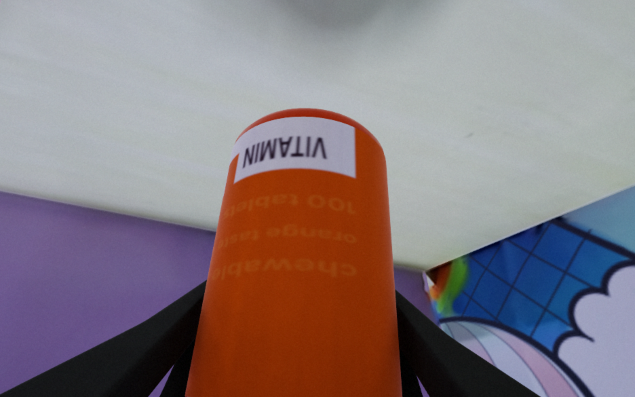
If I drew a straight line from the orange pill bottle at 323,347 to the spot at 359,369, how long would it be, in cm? 0.9 centimetres.
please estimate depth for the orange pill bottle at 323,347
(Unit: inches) 2.7 inches.
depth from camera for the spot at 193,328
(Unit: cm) 8.7 centimetres.
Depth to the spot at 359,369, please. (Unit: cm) 7.0 centimetres.
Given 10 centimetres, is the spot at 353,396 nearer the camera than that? Yes.
